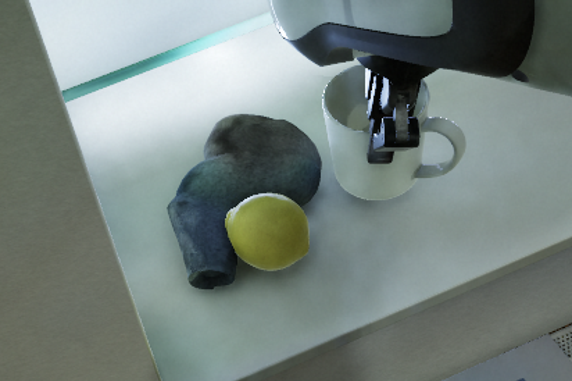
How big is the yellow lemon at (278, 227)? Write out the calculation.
True size ≈ 7.0 cm
Opposite edges: (233, 247), (306, 215)
Size in the image = √((306 − 233)² + (247 − 215)²) = 80 px
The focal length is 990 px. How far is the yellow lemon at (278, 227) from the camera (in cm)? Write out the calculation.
Depth = focal length × true size ÷ size in the image = 990 × 7.0 ÷ 80 = 86.6 cm
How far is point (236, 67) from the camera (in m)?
1.09
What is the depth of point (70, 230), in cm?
65.2
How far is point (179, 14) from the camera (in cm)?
100.9
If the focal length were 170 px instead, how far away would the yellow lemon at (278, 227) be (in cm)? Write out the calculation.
Depth = focal length × true size ÷ size in the image = 170 × 7.0 ÷ 80 = 14.9 cm
